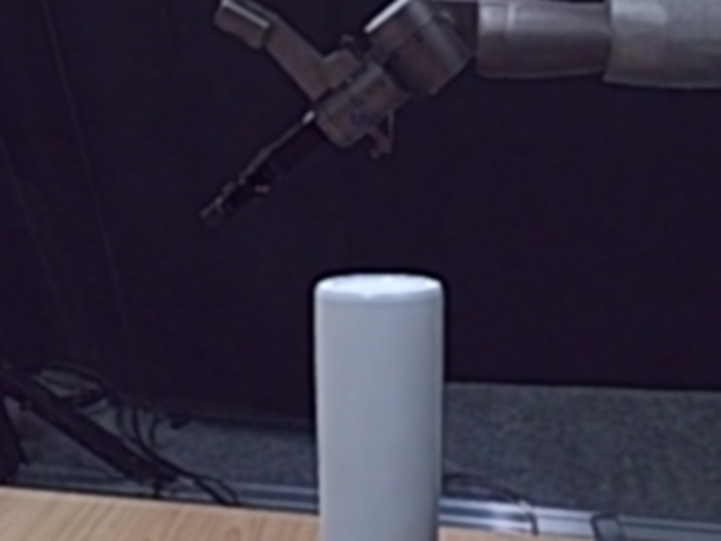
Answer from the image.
Say the depth of the spot at x=610, y=59.

About 61.4 cm

Say the depth of the spot at x=243, y=10.

About 65.2 cm

Say the depth of the spot at x=680, y=8.

About 58.1 cm

Say the depth of the spot at x=674, y=8.

About 58.2 cm

Say the depth of the spot at x=472, y=42.

About 70.1 cm

